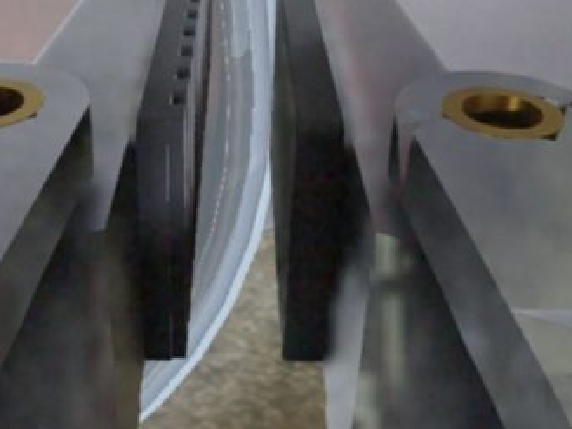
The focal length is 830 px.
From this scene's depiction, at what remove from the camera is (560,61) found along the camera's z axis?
293mm

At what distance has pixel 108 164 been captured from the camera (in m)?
0.045

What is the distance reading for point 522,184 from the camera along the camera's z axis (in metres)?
0.037

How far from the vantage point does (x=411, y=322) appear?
0.043m

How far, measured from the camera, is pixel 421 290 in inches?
1.65

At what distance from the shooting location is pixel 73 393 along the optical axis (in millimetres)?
44

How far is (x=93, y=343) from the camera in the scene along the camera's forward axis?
43 millimetres

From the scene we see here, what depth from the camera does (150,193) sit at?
0.054 m

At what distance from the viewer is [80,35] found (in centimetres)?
6.1
